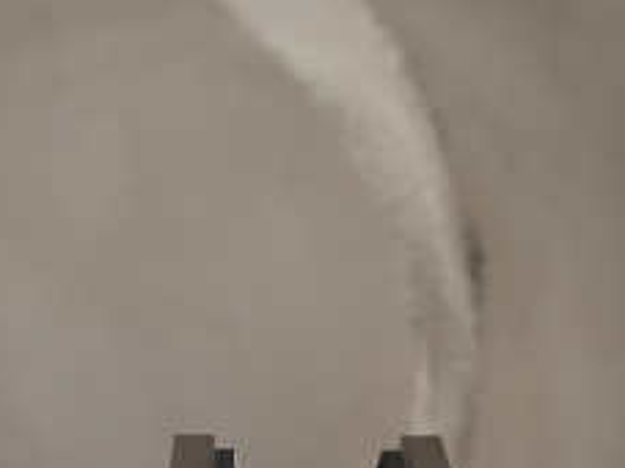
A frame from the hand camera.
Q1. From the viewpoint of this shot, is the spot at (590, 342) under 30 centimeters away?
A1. Yes

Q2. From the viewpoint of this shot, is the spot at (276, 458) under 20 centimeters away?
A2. No

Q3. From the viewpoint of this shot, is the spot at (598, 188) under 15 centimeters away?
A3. No

